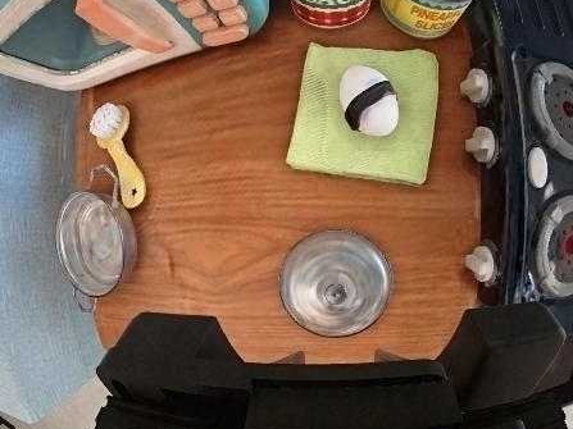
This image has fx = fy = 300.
How big is the sideways gap from the hand to the silver pot lid at pixel (x=344, y=286), and which way (cm)? Just the number. Positive means right.
0.5
Starting from the current fingertip position, how should the arm move in the gripper frame to reach the silver pot at pixel (x=91, y=218) (cm)? Just the number. Use signs: + is right and up and forward.
[-24.0, 3.9, 10.5]
Distance between end-effector fingertips and the white stove button at pixel (x=535, y=161) (cm)? Just the number.
18.8
